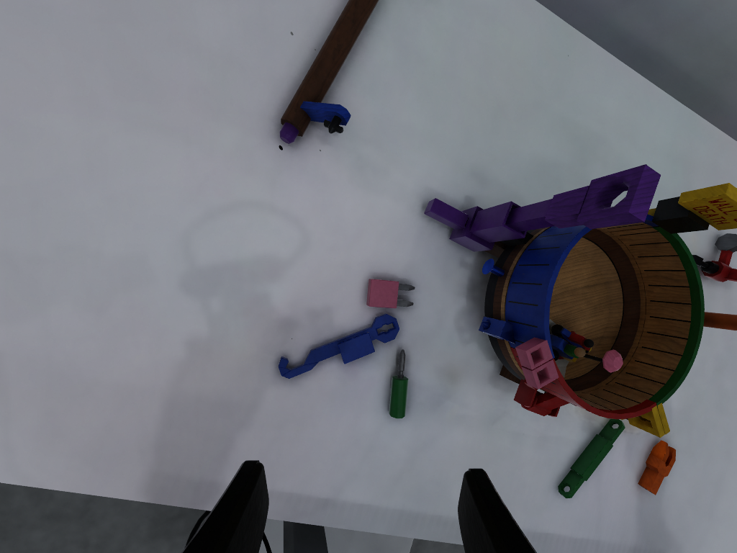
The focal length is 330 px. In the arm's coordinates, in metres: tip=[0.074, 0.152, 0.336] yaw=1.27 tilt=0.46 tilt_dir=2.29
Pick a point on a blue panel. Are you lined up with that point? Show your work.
Blue panel: at (546, 249)
Where the gripper would land: (307, 335)
Error right in the image ≈ 0.210 m
Error up in the image ≈ 0.088 m
Image right, in the arm's axes = (cos(yaw), sin(yaw)) = (cos(1.27), sin(1.27)) = (0.296, 0.955)
Image up, in the arm's axes = (-sin(yaw), cos(yaw)) = (-0.955, 0.296)
Move = error right × image right + error up × image up = 0.210 × (0.296, 0.955) + 0.088 × (-0.955, 0.296) = (-0.022, 0.227) m
Goal = tip + move = (0.074, 0.152) + (-0.022, 0.227) = (0.052, 0.379) m
Distance to move = √((-0.022)² + 0.227²) = 0.228 m
Lined up (within 0.02 m)? 0.228 ≥ 0.02, so no
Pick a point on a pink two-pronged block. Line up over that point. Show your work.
Pink two-pronged block: at (386, 298)
Where the gripper would land: (307, 335)
Error right in the image ≈ 0.083 m
Error up in the image ≈ 0.039 m
Image right, in the arm's axes = (cos(yaw), sin(yaw)) = (cos(1.27), sin(1.27)) = (0.296, 0.955)
Image up, in the arm's axes = (-sin(yaw), cos(yaw)) = (-0.955, 0.296)
Move = error right × image right + error up × image up = 0.083 × (0.296, 0.955) + 0.039 × (-0.955, 0.296) = (-0.013, 0.091) m
Goal = tip + move = (0.074, 0.152) + (-0.013, 0.091) = (0.061, 0.243) m
Distance to move = √((-0.013)² + 0.091²) = 0.092 m
Lined up before the move (within 0.02 m)? 0.092 ≥ 0.02, so no
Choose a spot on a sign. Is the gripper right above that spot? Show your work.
Sign: at (714, 204)
Where the gripper would land: (307, 335)
Error right in the image ≈ 0.307 m
Error up in the image ≈ 0.121 m
Image right, in the arm's axes = (cos(yaw), sin(yaw)) = (cos(1.27), sin(1.27)) = (0.296, 0.955)
Image up, in the arm's axes = (-sin(yaw), cos(yaw)) = (-0.955, 0.296)
Move = error right × image right + error up × image up = 0.307 × (0.296, 0.955) + 0.121 × (-0.955, 0.296) = (-0.025, 0.329) m
Goal = tip + move = (0.074, 0.152) + (-0.025, 0.329) = (0.049, 0.481) m
Distance to move = √((-0.025)² + 0.329²) = 0.330 m
Lined up (within 0.02 m)? 0.330 ≥ 0.02, so no
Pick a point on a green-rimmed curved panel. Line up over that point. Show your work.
Green-rimmed curved panel: at (666, 260)
Where the gripper would land: (307, 335)
Error right in the image ≈ 0.358 m
Error up in the image ≈ 0.079 m
Image right, in the arm's axes = (cos(yaw), sin(yaw)) = (cos(1.27), sin(1.27)) = (0.296, 0.955)
Image up, in the arm's axes = (-sin(yaw), cos(yaw)) = (-0.955, 0.296)
Move = error right × image right + error up × image up = 0.358 × (0.296, 0.955) + 0.079 × (-0.955, 0.296) = (0.031, 0.365) m
Goal = tip + move = (0.074, 0.152) + (0.031, 0.365) = (0.105, 0.517) m
Distance to move = √(0.031² + 0.365²) = 0.366 m
Lined up before the move (within 0.02 m)? 0.366 ≥ 0.02, so no
